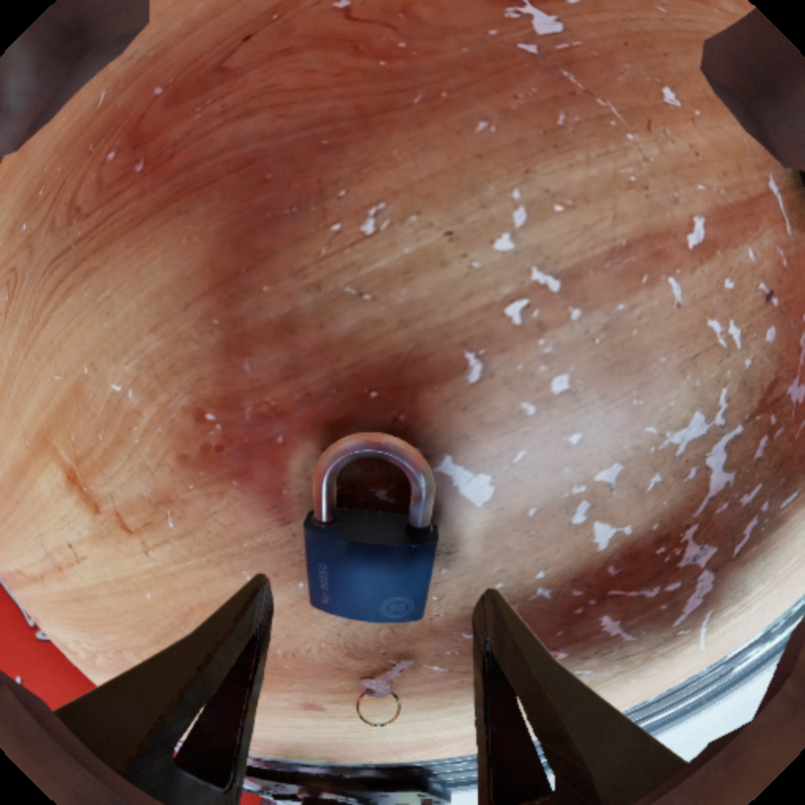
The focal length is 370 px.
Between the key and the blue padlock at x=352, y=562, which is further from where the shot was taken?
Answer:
When the blue padlock at x=352, y=562 and the key are compared by camera distance, the farther is the key.
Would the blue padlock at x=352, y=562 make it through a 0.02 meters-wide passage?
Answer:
No.
